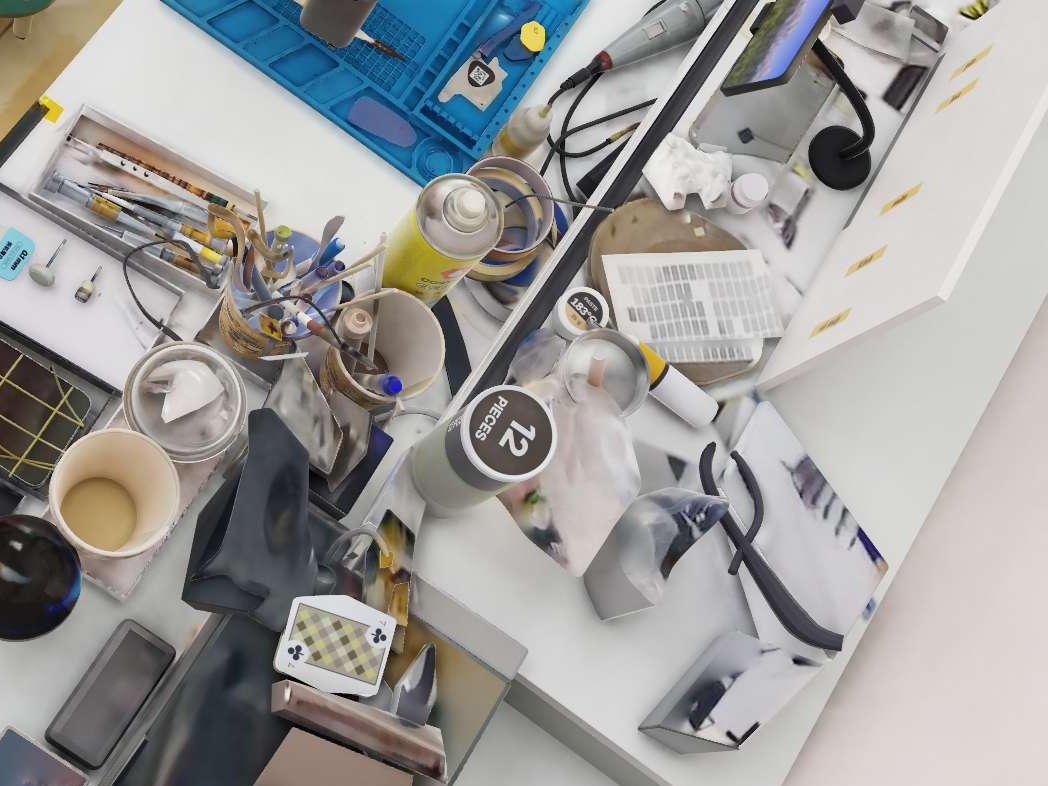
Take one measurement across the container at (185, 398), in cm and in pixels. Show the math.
Real span ~ 8.9 cm
Edges: (138, 360), (234, 439)
Span in the image = sqrt((234 - 138)**2 + (439 - 360)**2) = 124 px
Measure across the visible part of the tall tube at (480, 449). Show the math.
Real span ~ 6.4 cm
Edges: (460, 410), (502, 491)
Span in the image = sqrt((502 - 460)**2 + (491 - 410)**2) = 91 px
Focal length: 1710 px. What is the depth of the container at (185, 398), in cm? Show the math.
Depth = focal length * real span / span in the image = 1710 * 8.9 / 124 = 122.7 cm
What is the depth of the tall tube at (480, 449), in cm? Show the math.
Depth = focal length * real span / span in the image = 1710 * 6.4 / 91 = 120.3 cm
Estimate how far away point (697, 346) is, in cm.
135.1
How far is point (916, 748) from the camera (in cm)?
115.5
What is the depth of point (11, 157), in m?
1.348
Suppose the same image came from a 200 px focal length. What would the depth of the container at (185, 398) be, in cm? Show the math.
Depth = focal length * real span / span in the image = 200 * 8.9 / 124 = 14.4 cm
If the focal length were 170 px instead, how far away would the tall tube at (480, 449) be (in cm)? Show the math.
Depth = focal length * real span / span in the image = 170 * 6.4 / 91 = 12.0 cm
